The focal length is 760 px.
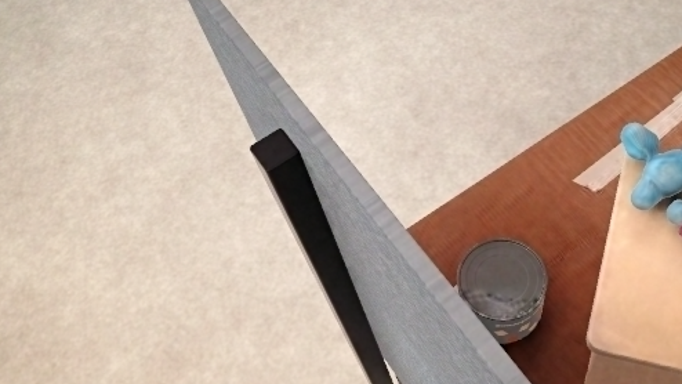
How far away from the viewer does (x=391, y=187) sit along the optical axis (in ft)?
4.622

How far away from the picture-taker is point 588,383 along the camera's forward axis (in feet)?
1.705

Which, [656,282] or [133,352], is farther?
[133,352]

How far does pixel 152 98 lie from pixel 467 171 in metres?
0.683

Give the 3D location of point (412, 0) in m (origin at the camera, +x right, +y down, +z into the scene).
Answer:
(0.153, -0.409, 1.634)

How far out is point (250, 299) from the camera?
1.343 metres

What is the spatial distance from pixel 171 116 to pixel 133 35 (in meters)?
0.260

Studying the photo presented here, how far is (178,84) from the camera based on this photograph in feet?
5.332

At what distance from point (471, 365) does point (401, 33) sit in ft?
4.426

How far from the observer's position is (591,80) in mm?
1451

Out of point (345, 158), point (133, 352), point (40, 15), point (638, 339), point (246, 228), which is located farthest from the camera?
point (40, 15)

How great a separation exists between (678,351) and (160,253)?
3.688 feet

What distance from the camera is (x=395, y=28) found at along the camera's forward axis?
160.2cm

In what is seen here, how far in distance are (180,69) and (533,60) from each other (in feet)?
2.424

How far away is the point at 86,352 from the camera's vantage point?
53.03 inches

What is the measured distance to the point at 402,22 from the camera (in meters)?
1.607

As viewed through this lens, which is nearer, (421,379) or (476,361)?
(476,361)

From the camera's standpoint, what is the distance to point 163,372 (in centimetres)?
130.2

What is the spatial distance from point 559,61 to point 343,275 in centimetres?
110.8

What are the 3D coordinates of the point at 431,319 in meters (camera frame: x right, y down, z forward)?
(0.040, 0.056, 0.330)

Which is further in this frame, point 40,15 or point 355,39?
point 40,15

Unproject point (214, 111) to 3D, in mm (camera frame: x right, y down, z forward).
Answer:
(-256, -164, 1573)

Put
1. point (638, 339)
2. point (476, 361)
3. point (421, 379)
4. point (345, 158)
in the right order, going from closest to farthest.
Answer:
point (476, 361) < point (345, 158) < point (638, 339) < point (421, 379)
